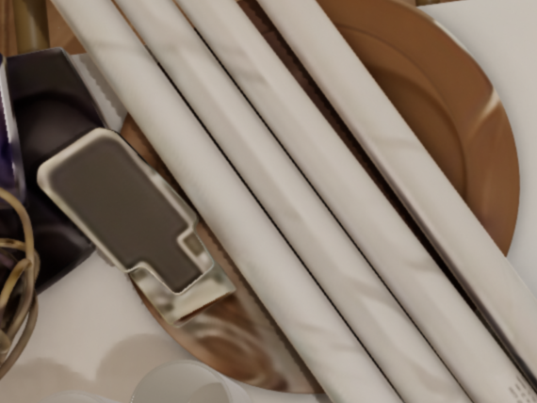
### Quick check: width of the pale framed small mirror?
Approx. 6.9 cm.

### wondering how long the pale framed small mirror is
Approx. 16.4 cm.

### how far is it the pale framed small mirror at <154, 218> to the marbled paper roll at <301, 315>
Approx. 14.1 cm.

